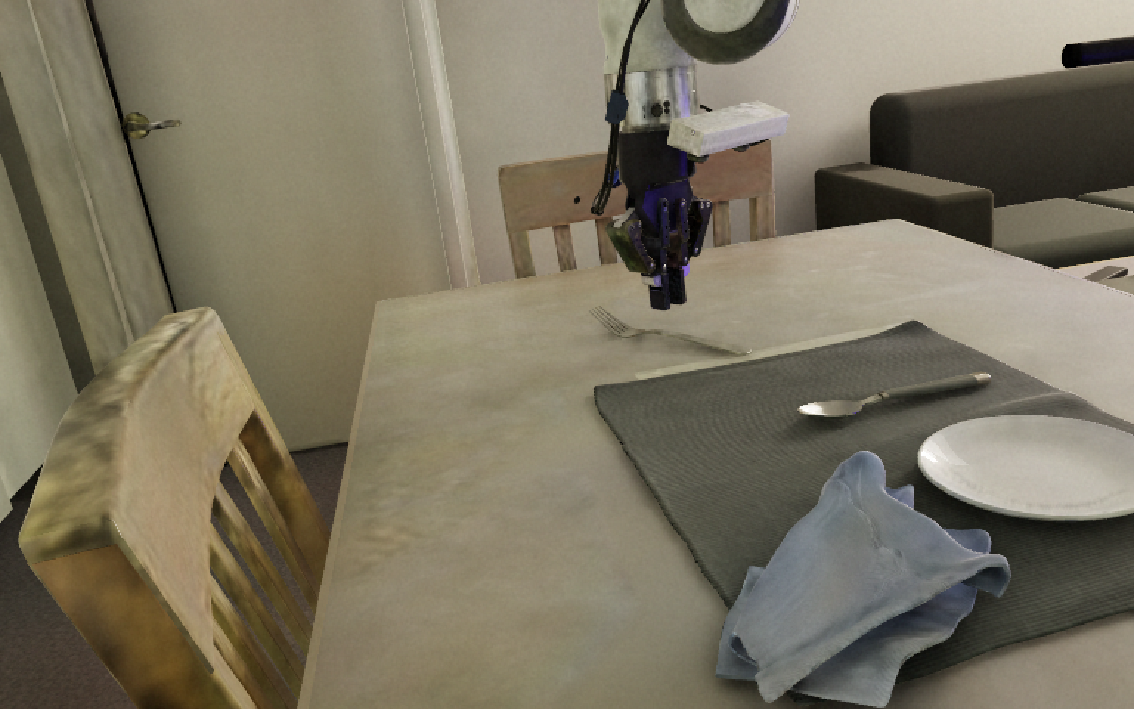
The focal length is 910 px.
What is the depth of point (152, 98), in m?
2.383
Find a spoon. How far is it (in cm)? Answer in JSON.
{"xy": [842, 411], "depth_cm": 70.4}
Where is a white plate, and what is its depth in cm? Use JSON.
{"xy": [1090, 467], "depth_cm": 57.3}
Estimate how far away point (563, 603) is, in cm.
51.7
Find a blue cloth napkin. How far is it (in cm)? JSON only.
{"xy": [876, 600], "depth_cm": 43.0}
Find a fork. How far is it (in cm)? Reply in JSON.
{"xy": [625, 333], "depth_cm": 97.0}
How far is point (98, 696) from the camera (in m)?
1.738
